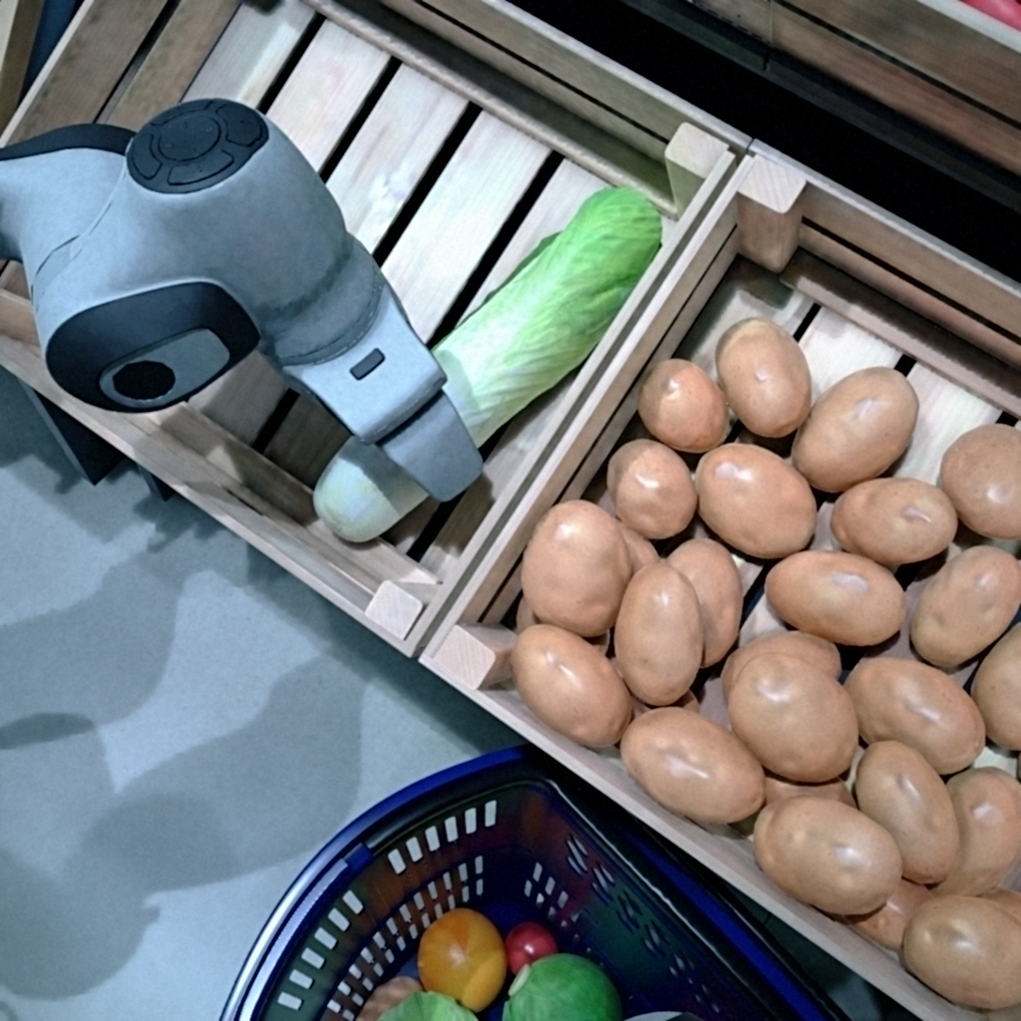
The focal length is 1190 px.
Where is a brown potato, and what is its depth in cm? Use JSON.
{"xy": [800, 708], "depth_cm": 69.5}
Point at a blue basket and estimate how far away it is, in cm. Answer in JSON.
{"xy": [661, 873], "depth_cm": 81.6}
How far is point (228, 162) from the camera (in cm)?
57.5
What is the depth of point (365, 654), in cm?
124.4
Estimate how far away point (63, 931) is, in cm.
111.2
